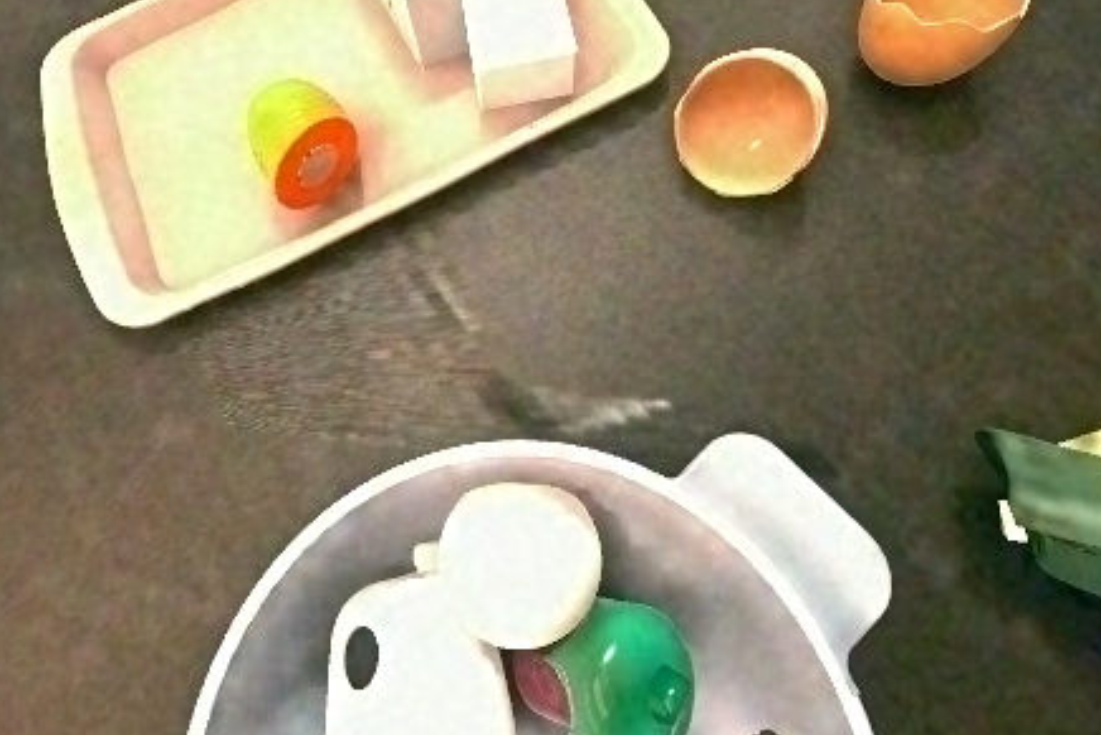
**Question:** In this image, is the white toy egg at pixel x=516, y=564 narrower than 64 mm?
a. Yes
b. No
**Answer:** a.

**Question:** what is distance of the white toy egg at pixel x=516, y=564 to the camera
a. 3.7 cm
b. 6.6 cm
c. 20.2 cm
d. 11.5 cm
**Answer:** d.

